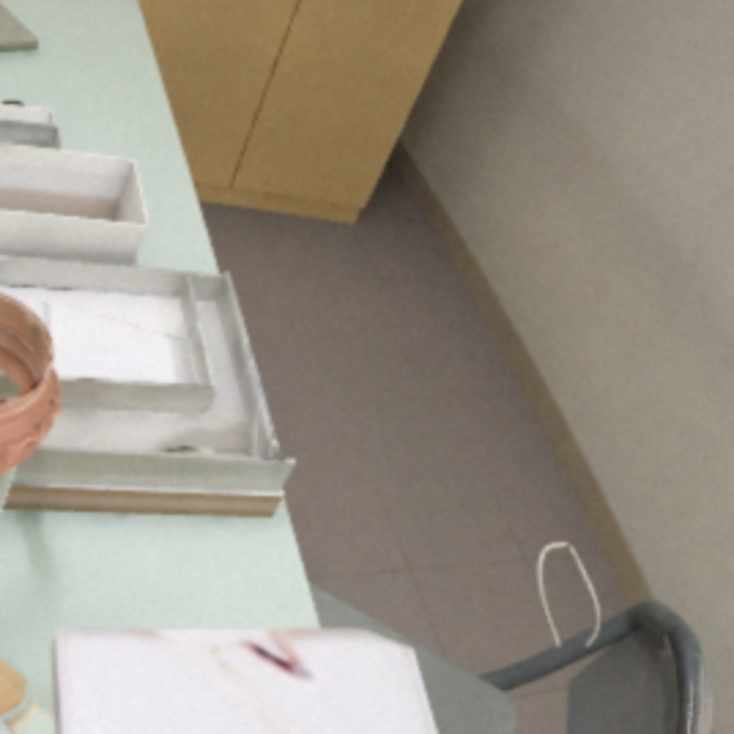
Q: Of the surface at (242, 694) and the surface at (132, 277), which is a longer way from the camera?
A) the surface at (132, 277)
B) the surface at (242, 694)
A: A
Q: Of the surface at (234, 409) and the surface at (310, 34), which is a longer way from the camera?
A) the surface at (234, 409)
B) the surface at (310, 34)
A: B
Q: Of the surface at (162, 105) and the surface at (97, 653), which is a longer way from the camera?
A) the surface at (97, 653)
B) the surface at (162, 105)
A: B
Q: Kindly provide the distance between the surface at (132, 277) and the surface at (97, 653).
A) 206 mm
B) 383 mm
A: B
